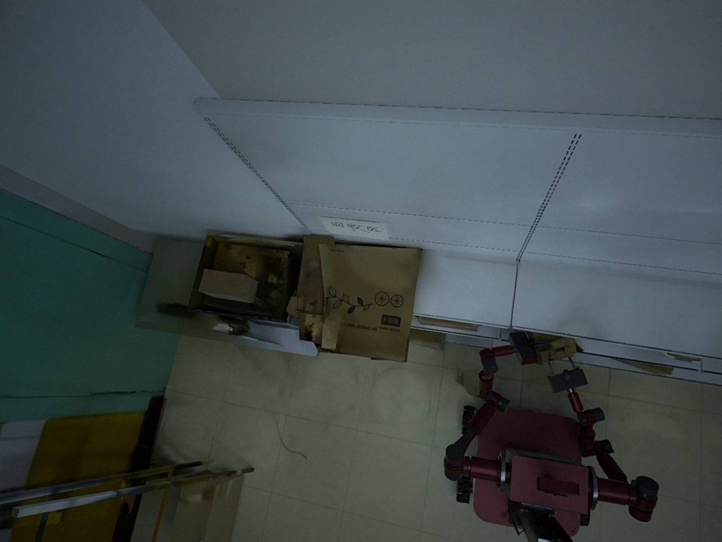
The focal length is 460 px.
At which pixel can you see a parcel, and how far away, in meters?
[234, 287], 2.176 meters

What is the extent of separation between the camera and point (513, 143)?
105.4 centimetres

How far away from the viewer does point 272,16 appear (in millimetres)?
845

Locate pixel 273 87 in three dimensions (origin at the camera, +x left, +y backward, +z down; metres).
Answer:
(0.205, -1.068, -0.430)

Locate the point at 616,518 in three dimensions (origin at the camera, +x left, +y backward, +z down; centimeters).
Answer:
(-146.5, -262.1, 142.0)

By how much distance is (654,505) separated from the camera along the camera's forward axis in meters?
1.88

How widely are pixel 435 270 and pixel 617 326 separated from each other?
0.73 m

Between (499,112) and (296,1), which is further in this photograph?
(499,112)

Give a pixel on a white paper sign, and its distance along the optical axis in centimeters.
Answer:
(351, 226), 185.2 centimeters

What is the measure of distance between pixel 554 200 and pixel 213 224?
5.575ft

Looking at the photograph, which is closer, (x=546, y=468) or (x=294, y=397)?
(x=546, y=468)

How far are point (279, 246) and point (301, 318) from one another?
55.2 cm

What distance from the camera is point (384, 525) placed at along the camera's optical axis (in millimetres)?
2852

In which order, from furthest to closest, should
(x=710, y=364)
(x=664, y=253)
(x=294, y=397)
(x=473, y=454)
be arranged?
(x=294, y=397)
(x=473, y=454)
(x=710, y=364)
(x=664, y=253)

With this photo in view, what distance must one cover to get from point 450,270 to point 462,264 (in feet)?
0.19

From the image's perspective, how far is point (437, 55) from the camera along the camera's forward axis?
868mm

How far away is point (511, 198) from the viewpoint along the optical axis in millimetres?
1346

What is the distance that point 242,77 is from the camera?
3.455ft

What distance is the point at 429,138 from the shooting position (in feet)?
3.60
